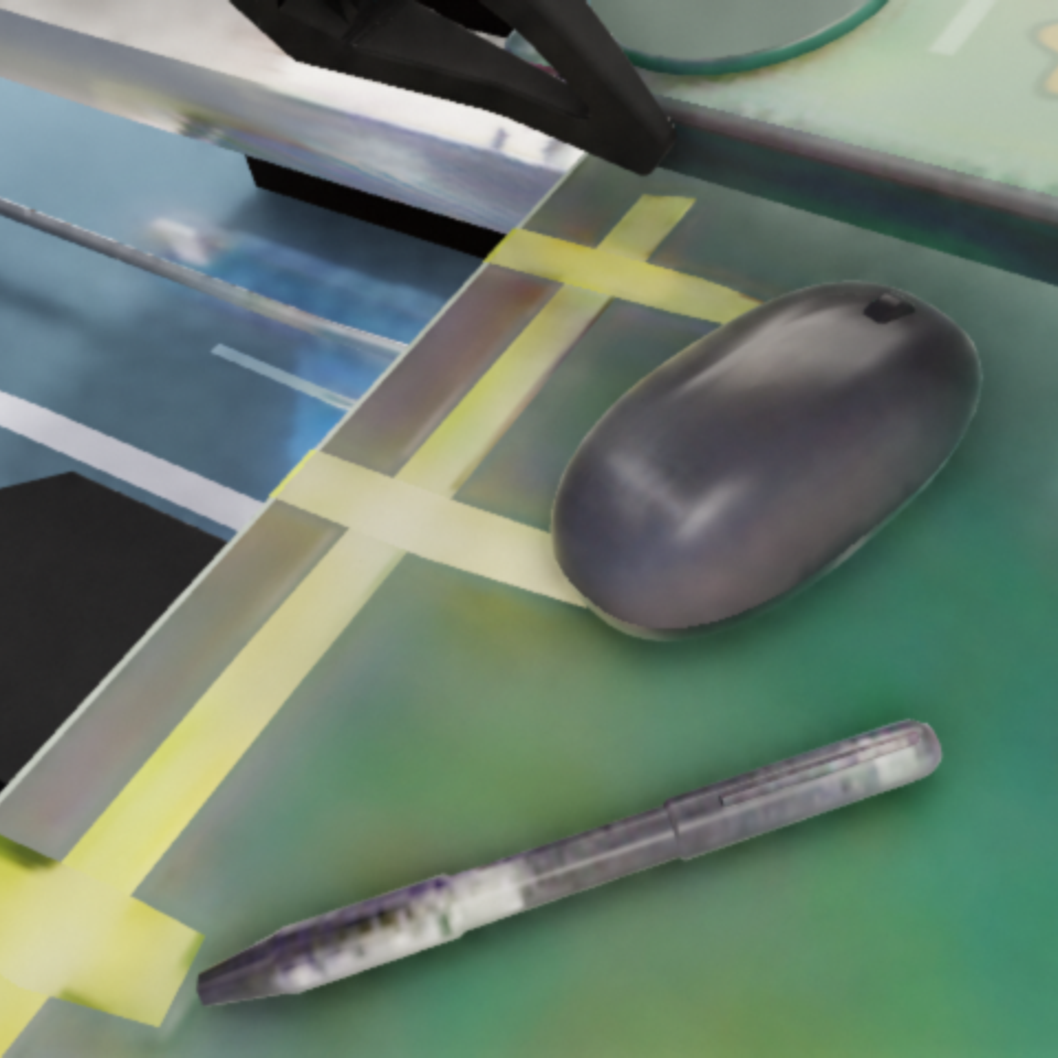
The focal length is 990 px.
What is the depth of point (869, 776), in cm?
16.6
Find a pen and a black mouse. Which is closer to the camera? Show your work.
Pen: pixel (272, 966), depth ≈ 14.8 cm
Black mouse: pixel (697, 541), depth ≈ 17.3 cm
Depths: 14.8 < 17.3
Closer: pen
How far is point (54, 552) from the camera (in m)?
0.775
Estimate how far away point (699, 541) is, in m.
0.174
